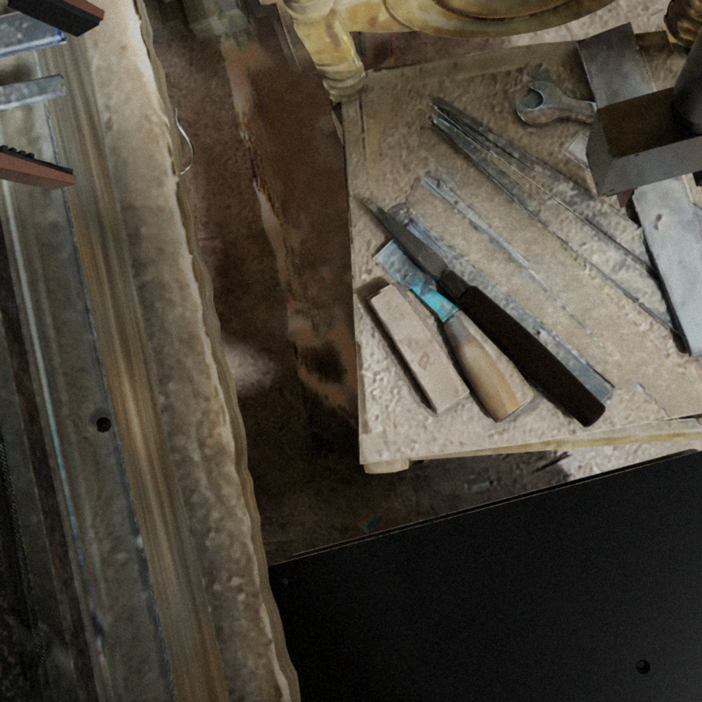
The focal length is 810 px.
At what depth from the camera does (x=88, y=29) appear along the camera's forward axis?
1.304 ft

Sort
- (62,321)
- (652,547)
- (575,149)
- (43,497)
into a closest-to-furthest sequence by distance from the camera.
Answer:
(43,497) < (62,321) < (652,547) < (575,149)

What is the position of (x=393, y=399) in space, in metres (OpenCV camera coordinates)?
(0.042, 0.048, 0.799)

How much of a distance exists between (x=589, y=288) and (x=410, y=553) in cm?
31.4

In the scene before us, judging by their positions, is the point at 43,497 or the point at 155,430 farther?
the point at 155,430

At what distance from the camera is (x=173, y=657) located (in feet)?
2.039

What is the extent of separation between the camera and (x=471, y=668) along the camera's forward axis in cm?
77.3

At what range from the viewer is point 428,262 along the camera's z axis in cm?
79.4

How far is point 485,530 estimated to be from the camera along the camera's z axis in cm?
78.8

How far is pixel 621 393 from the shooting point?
766 mm

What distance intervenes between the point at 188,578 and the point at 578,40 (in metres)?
0.652

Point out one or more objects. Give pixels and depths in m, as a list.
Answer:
- long tapered metal strip (575, 197): 0.800 m
- metal spanner (558, 103): 0.819 m
- wooden handled chisel (496, 377): 0.760 m
- flat metal bar (639, 287): 0.775 m
- pale beige block (413, 334): 0.786 m
- long dark handled chisel (558, 375): 0.743 m

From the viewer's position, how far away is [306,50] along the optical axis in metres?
1.173

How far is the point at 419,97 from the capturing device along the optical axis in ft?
2.793

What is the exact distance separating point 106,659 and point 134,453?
0.515 ft

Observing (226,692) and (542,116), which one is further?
(542,116)

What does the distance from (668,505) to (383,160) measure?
0.444 m

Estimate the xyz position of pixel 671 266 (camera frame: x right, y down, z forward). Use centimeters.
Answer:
(30.4, -8.0, 76.6)
